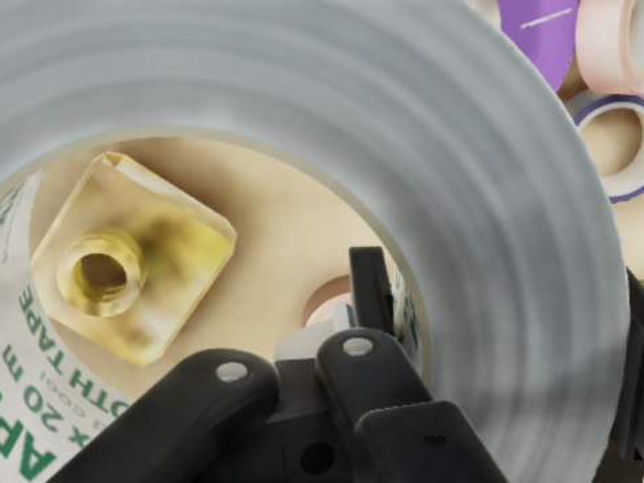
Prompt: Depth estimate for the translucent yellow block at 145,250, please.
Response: 0.26 m

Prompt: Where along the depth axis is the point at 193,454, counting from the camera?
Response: 0.10 m

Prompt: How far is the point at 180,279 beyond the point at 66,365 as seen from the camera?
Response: 0.08 m

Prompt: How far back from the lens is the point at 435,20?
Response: 0.12 m

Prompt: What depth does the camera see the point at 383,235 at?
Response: 0.13 m

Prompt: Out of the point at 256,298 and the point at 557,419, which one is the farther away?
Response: the point at 256,298

